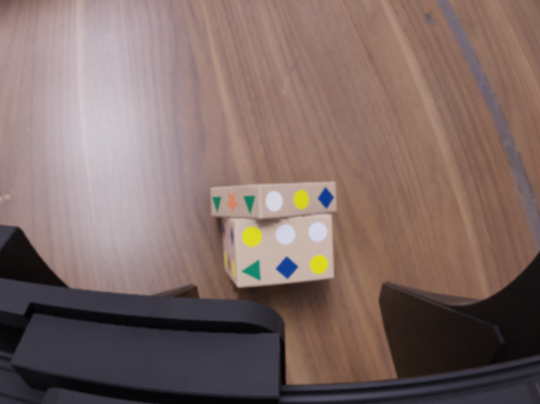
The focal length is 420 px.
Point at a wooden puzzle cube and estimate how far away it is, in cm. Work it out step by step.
Position in the image: (256, 241)
Opposite edges: (272, 183), (279, 284)
Size in pixels = sqrt((279 - 272)**2 + (284 - 183)**2) = 101 px
Physical size ~ 5.6 cm
Depth = focal length * physical size / size in pixels = 420 * 5.6 / 101 = 23.3 cm
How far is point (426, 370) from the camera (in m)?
0.102
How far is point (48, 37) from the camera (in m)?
0.297
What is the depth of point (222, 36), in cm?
33.2
